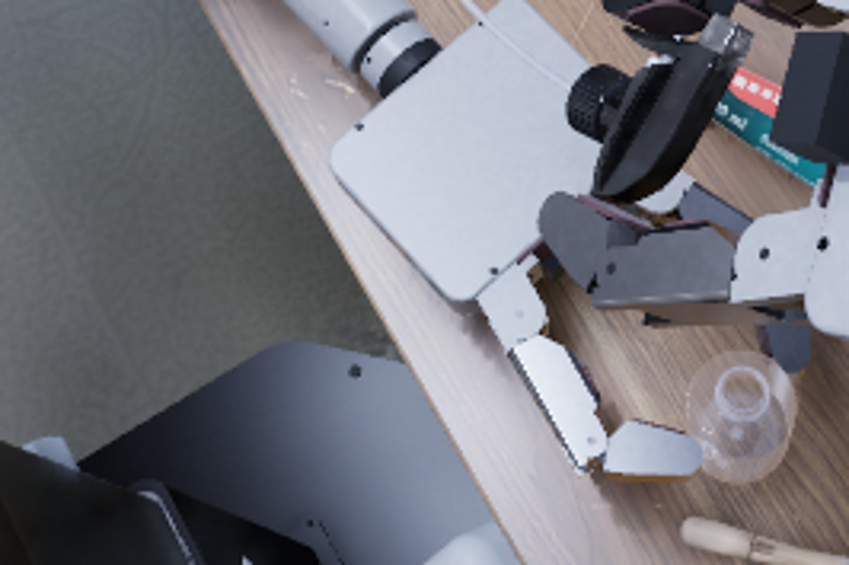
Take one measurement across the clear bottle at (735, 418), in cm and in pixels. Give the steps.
Real span ≈ 5.7 cm
Edges: (686, 418), (793, 418)
Span in pixels = 793 − 686 = 107 px
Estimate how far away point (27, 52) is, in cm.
204.1
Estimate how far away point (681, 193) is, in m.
0.925
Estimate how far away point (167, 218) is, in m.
1.960
